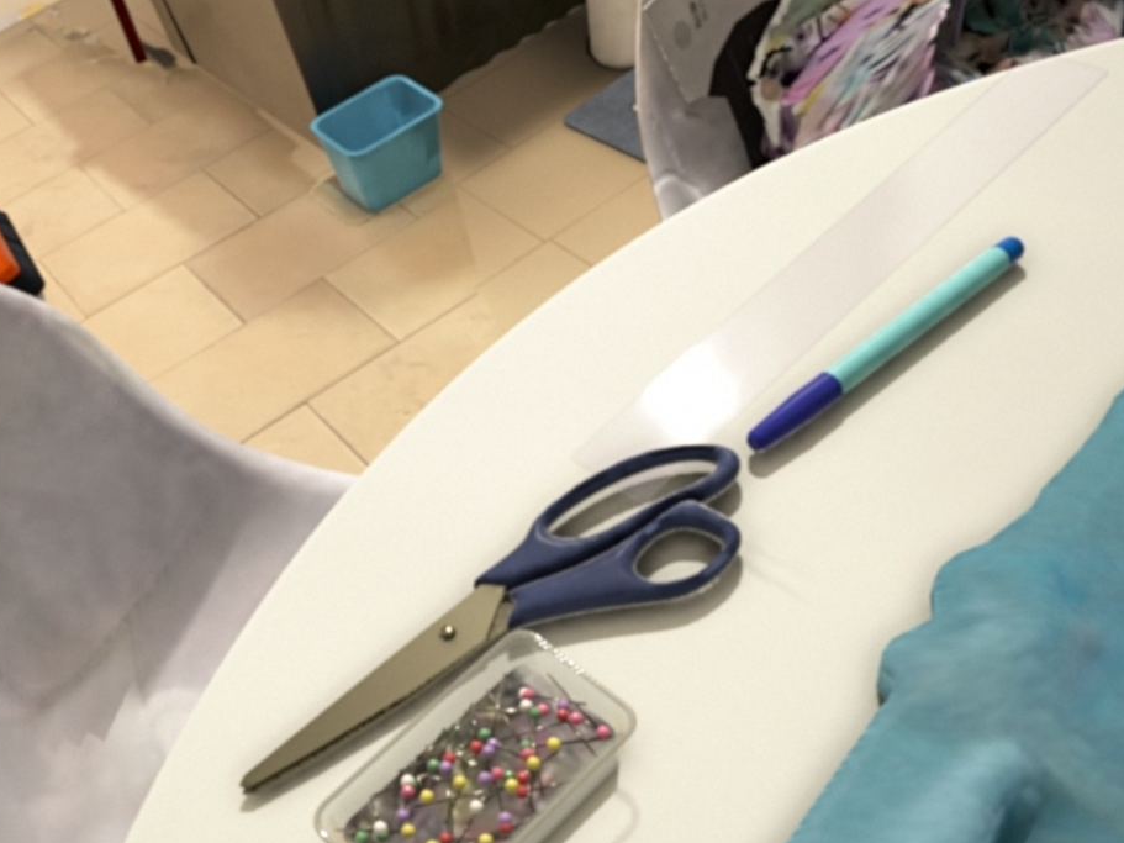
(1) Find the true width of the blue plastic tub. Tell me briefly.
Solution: It measures about 194 mm.
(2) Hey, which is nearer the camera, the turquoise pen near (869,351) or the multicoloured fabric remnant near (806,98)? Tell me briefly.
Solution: The turquoise pen sits closer.
